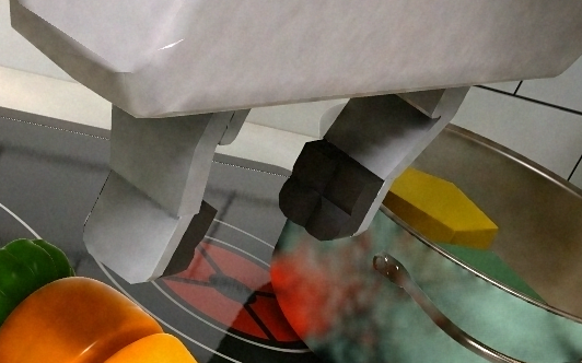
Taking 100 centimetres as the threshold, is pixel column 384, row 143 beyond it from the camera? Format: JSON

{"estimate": false}

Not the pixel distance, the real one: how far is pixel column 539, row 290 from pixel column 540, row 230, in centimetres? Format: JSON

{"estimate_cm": 1.9}

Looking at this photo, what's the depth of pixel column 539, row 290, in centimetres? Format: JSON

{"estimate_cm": 66.8}

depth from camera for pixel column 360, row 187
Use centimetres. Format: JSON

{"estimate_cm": 48.4}

